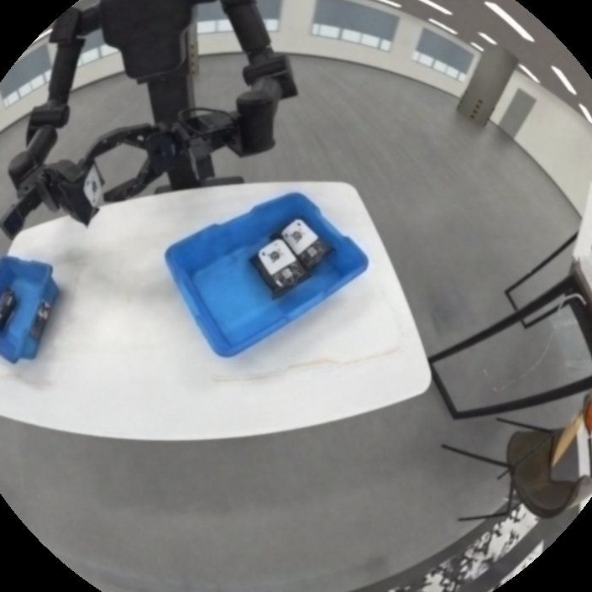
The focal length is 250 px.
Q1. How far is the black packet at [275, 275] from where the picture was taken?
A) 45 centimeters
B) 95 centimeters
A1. A

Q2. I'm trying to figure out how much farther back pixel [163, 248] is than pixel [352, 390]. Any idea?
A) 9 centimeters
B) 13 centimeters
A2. A

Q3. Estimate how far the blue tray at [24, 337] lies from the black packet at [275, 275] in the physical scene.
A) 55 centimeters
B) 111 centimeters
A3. A

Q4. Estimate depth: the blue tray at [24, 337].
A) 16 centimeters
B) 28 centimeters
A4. B

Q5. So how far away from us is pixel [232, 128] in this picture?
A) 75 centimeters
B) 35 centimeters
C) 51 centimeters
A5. B

